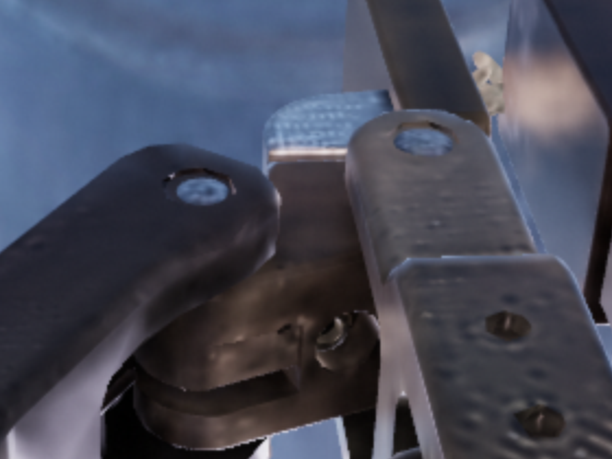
> distance from camera to pixel (27, 86)?
1. 226 millimeters 2. 97 millimeters 3. 148 millimeters 4. 64 millimeters
1
> Compute the depth of pixel (427, 40) in camera coordinates.
1. 290 millimeters 2. 150 millimeters
2
> Depth reading at pixel (51, 335)?
1. 162 millimeters 2. 107 millimeters
2
> is the camera less than 100 millimeters away from pixel (130, 33)
1. No 2. Yes
1
> How far is pixel (25, 206) from where the picture was taken?
1. 487 millimeters 2. 223 millimeters 3. 102 millimeters
2
> Report the depth value at pixel (473, 42).
1. 120 millimeters 2. 246 millimeters
2
> For this image, determine the depth of pixel (331, 31).
1. 444 millimeters 2. 245 millimeters 3. 135 millimeters 4. 74 millimeters
2
